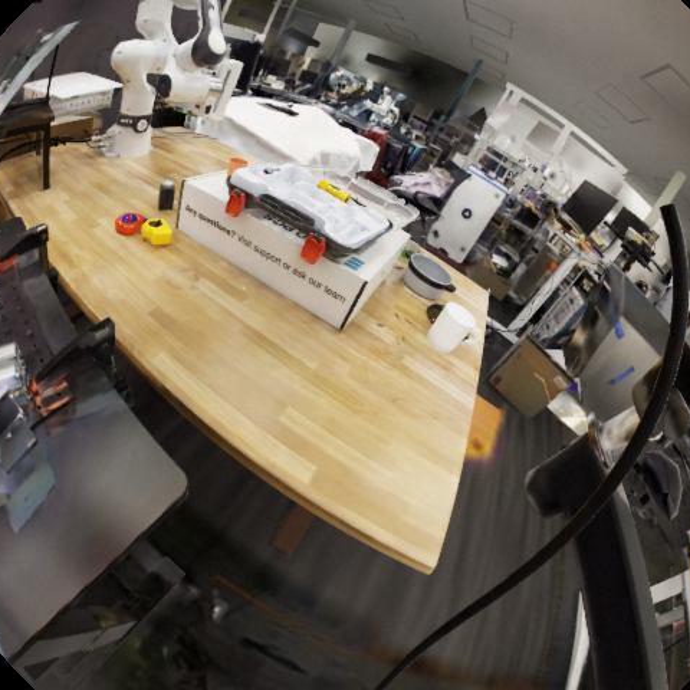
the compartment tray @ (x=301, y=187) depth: 23.1 in.
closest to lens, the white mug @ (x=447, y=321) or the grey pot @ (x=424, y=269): The white mug.
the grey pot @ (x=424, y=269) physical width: 5.3 in.
